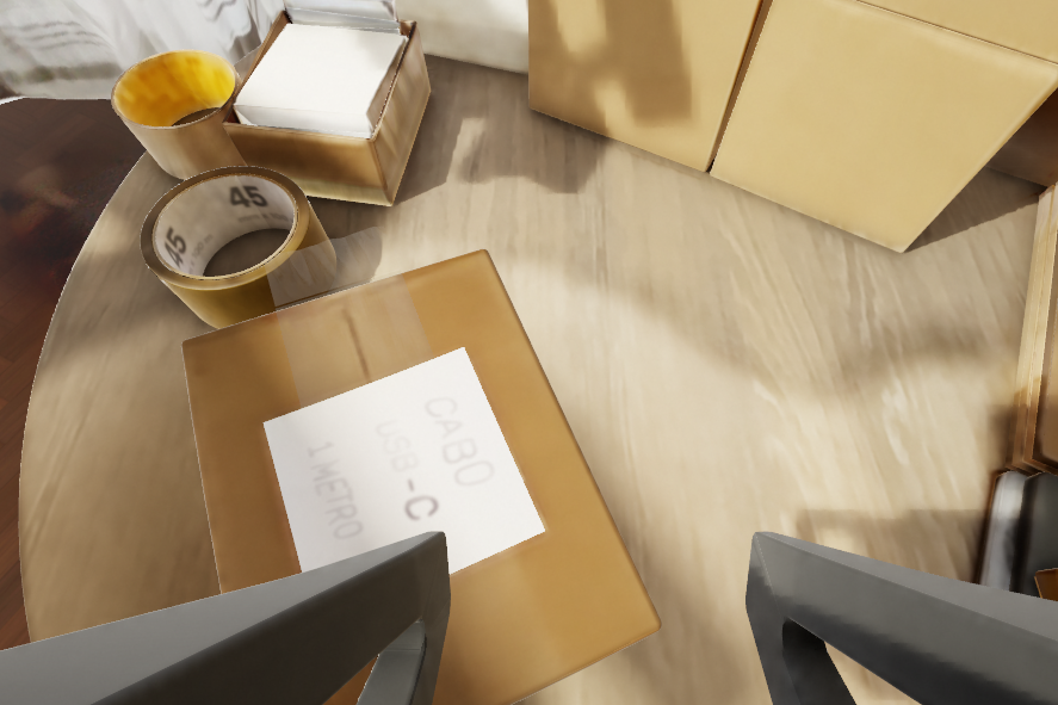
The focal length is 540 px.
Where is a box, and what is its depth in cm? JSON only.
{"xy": [899, 142], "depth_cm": 31.8}
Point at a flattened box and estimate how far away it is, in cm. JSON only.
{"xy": [1046, 224], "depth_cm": 37.4}
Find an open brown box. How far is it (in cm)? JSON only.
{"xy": [381, 156], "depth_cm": 34.5}
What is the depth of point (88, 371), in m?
0.317
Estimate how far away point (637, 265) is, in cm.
36.3
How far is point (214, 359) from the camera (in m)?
0.180
